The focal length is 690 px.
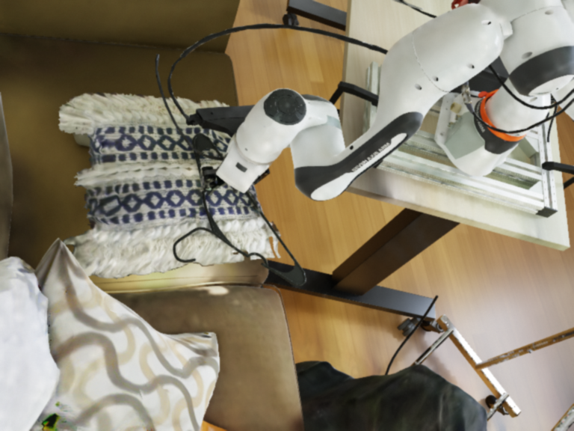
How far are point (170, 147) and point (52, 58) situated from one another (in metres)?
0.429

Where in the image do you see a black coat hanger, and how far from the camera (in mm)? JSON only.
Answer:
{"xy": [297, 274], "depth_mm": 1520}

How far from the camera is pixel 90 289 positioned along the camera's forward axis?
49.23 inches

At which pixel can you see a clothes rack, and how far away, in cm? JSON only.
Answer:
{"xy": [501, 402], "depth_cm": 213.1}

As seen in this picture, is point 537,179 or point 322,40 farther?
point 322,40

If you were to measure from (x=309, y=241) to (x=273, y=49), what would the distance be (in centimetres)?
78.6

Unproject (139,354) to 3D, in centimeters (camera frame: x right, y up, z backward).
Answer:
(-27.0, -25.3, -125.5)

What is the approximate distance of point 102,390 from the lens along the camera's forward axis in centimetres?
117.7

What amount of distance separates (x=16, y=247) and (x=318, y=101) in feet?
2.402

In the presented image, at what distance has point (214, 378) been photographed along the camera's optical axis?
1.412 metres

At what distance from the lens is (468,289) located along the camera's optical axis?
2417 mm

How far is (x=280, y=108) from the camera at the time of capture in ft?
3.709

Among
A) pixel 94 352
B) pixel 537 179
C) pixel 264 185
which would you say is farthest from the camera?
pixel 264 185

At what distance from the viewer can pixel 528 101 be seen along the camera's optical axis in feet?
4.583

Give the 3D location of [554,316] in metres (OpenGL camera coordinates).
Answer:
(0.976, -0.366, -2.503)

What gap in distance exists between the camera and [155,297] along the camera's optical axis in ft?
4.990

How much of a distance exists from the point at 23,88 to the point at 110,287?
0.527 m

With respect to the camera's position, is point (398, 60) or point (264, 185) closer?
point (398, 60)

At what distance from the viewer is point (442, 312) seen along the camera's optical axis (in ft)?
7.661
